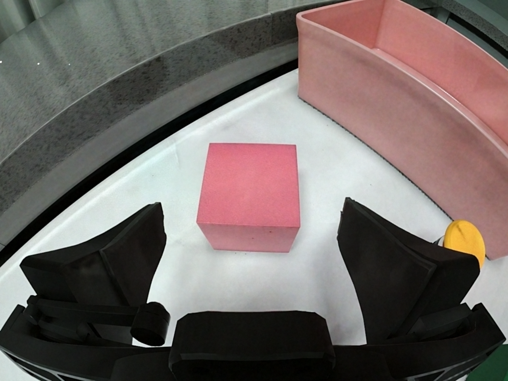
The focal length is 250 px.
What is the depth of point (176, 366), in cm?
2.3
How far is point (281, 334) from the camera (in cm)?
2.5
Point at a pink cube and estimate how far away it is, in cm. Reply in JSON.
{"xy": [243, 211], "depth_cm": 14.4}
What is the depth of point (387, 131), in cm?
20.6
